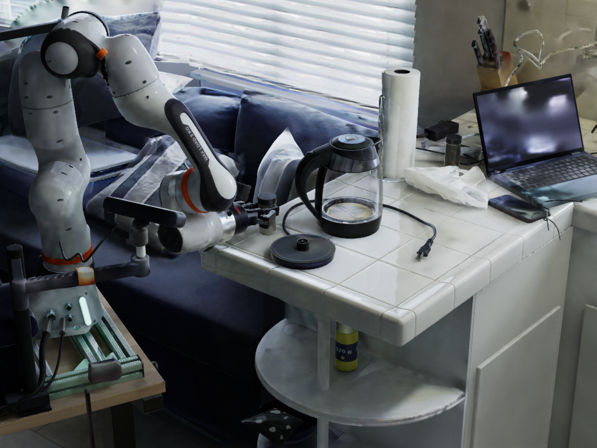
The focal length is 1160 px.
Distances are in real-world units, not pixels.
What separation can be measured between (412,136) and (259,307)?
2.532 ft

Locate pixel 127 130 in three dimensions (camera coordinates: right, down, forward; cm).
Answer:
(-62.6, -34.0, 425.4)

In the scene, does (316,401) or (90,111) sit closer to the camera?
(316,401)

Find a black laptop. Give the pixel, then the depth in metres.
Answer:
(522, 163), 3.124 metres

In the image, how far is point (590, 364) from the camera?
3073mm

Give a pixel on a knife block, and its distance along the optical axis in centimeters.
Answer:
(499,60), 344.2 centimeters

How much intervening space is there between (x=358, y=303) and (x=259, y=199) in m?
0.419

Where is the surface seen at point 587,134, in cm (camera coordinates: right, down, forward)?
(84.3, -26.1, 338.6)

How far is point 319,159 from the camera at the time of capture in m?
2.703

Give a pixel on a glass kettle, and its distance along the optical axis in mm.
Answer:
[346, 163], 2691 mm

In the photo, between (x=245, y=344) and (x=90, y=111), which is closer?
(x=245, y=344)

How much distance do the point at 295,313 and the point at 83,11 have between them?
3.260 ft

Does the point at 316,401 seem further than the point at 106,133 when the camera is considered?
No

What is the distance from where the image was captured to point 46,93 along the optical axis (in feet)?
7.978

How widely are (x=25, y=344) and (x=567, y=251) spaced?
139.5 centimetres

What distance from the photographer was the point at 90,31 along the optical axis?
2384 millimetres

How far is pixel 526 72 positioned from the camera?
3.587 m

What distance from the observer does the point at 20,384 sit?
8.064ft

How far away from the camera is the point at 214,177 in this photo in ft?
8.039

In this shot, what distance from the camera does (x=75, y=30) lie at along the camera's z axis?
235.8 centimetres

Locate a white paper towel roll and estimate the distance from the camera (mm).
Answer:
[401,100], 2994 mm
